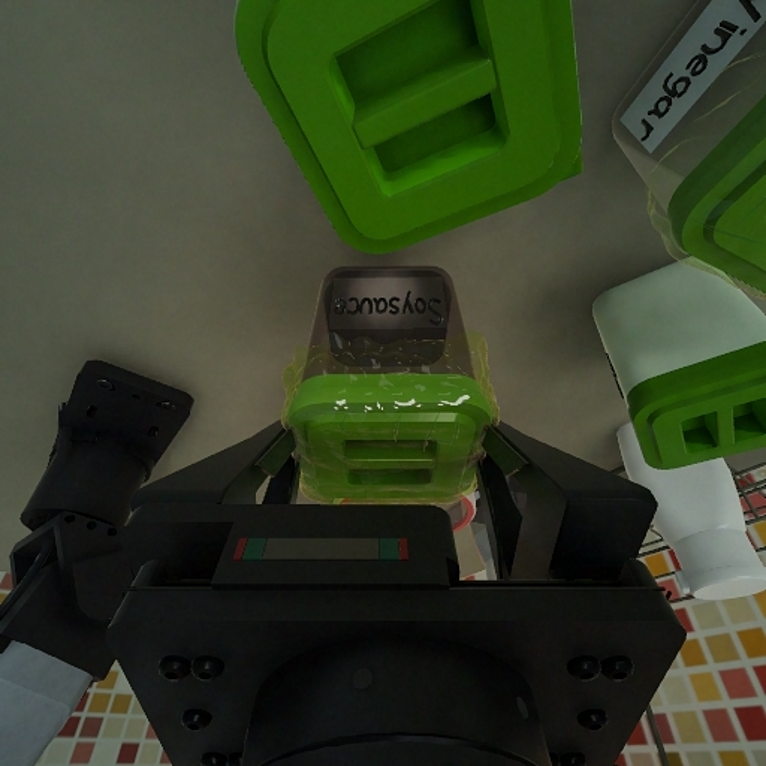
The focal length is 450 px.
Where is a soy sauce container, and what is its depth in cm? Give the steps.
Pixel: (371, 356)
Endpoints: (283, 385), (492, 385)
Size in pixels = 492 - 283 = 209 px
Physical size ~ 7.1 cm
Depth = focal length * physical size / size in pixels = 450 * 7.1 / 209 = 15.3 cm
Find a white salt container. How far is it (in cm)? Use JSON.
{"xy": [642, 346], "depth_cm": 21.6}
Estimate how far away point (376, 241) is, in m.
0.136
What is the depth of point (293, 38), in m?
0.096
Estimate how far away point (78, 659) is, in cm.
25.5
